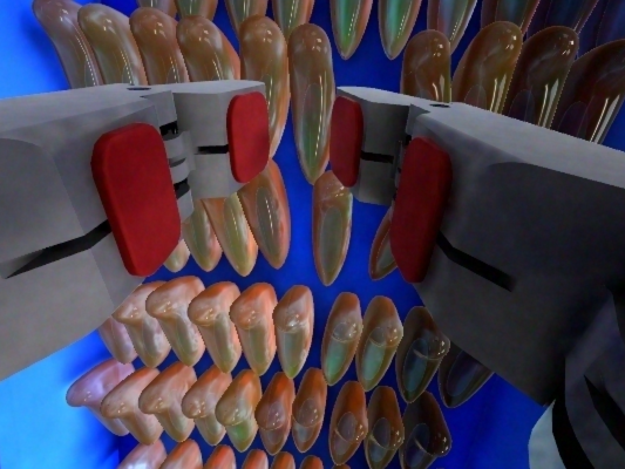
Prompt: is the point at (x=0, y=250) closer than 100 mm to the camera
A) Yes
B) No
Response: A)

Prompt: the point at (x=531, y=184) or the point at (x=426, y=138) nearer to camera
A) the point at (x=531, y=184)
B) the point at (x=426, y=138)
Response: A)

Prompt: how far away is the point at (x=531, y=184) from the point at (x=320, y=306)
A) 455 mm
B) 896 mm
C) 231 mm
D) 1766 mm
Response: C)

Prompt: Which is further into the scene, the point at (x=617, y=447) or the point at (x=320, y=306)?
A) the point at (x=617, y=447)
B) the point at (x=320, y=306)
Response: B)

